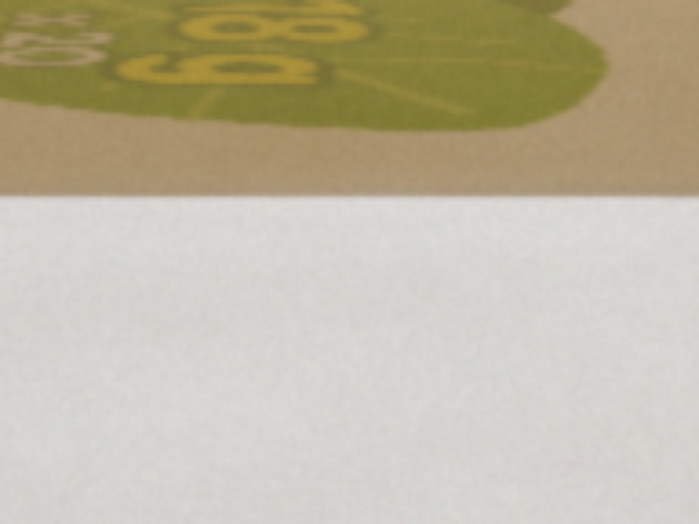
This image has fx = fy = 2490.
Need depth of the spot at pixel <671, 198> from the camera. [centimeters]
10.8 centimeters.
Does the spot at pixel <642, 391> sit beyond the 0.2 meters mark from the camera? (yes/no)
No.
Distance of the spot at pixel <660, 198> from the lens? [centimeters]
10.8 centimeters.
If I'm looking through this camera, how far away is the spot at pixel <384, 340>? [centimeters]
10.9 centimeters.
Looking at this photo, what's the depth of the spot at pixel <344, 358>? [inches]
4.3 inches.
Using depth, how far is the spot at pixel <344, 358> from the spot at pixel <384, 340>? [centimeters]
0.2 centimeters.
